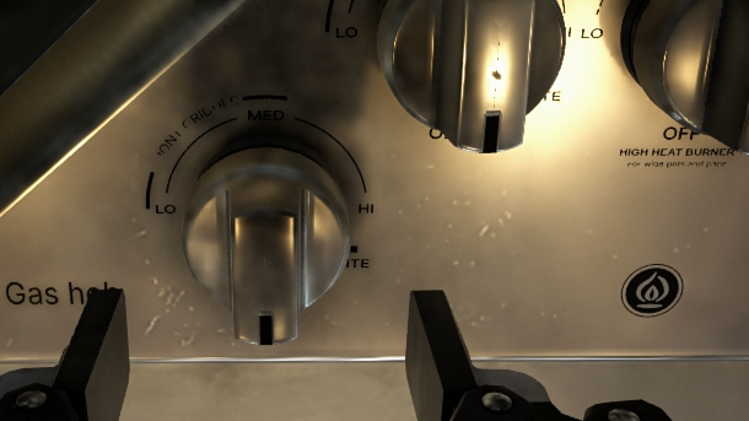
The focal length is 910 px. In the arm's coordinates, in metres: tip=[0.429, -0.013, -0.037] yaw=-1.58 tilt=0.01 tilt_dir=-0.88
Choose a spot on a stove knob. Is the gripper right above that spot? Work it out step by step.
Stove knob: pixel (279, 217)
Where the gripper would land: (267, 285)
Offset right in the picture: about 0.003 m
Offset up in the picture: about 0.017 m
Picture right, in the arm's axes = (cos(yaw), sin(yaw)) = (cos(-1.58), sin(-1.58)) = (-0.009, -1.000)
Picture up, in the arm's axes = (-sin(yaw), cos(yaw)) = (1.000, -0.009)
Move = offset right * picture right + offset up * picture up = 0.003 * (-0.009, -1.000) + 0.017 * (1.000, -0.009) = (0.017, -0.003) m
Goal = tip + move = (0.429, -0.013) + (0.017, -0.003) = (0.446, -0.016) m
Length of the move = sqrt(0.017^2 + (-0.003)^2) = 0.017 m
Lined up (within 0.02 m)? 0.017 < 0.02, so yes
